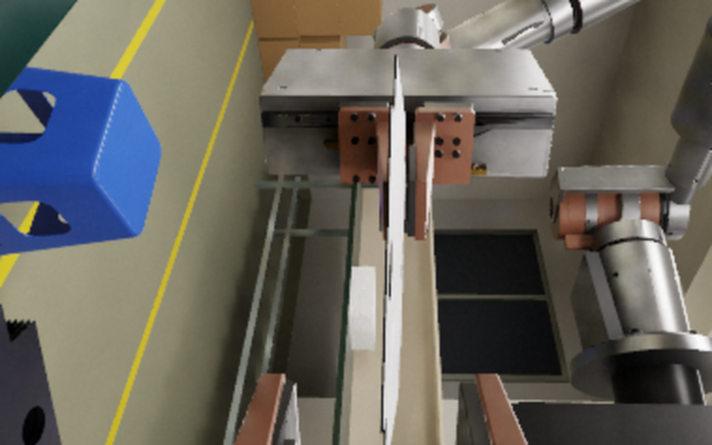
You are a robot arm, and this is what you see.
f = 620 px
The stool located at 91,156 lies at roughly 1.157 m from the camera.
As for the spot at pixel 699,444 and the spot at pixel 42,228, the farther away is the spot at pixel 42,228.
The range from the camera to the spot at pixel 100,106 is 1.218 m.
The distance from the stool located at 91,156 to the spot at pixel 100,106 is 0.121 m.
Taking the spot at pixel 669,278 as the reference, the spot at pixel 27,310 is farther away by 1.057 m.
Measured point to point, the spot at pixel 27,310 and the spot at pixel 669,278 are 1.648 m apart.
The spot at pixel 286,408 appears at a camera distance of 0.109 m.
